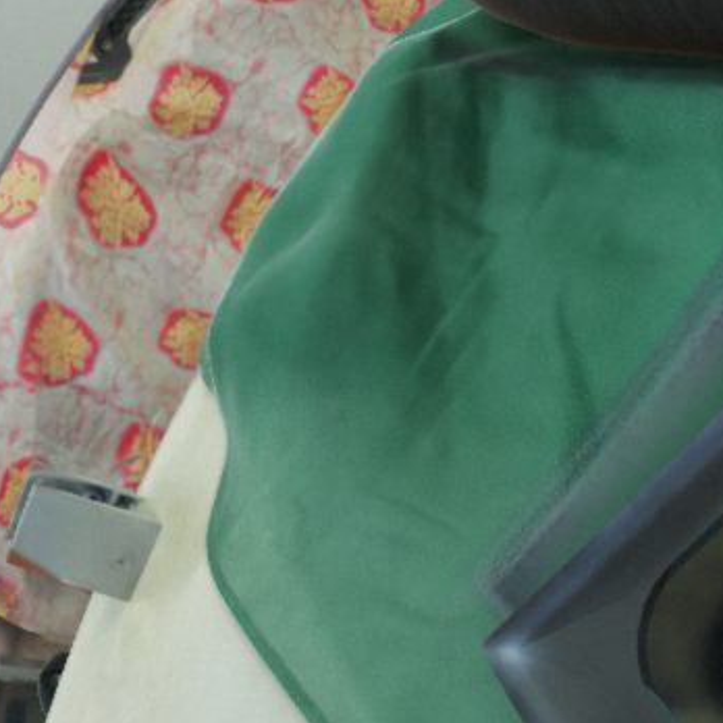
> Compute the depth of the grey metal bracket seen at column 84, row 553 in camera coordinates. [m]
The grey metal bracket seen at column 84, row 553 appears at a camera distance of 0.267 metres.
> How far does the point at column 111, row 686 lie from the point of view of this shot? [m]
The distance from the camera to the point at column 111, row 686 is 0.269 metres.
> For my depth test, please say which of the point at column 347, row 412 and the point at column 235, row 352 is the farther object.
Seen from the camera, of the point at column 347, row 412 and the point at column 235, row 352 the further one is the point at column 235, row 352.
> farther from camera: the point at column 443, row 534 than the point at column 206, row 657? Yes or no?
no
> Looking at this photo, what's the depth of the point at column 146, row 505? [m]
The depth at the point at column 146, row 505 is 0.295 metres.
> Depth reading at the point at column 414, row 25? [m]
The point at column 414, row 25 appears at a camera distance of 0.320 metres.
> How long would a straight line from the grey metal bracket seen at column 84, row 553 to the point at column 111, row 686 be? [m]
The distance of the grey metal bracket seen at column 84, row 553 from the point at column 111, row 686 is about 0.064 metres.
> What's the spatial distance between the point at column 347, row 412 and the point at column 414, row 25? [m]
Measured point to point, the point at column 347, row 412 and the point at column 414, row 25 are 0.228 metres apart.
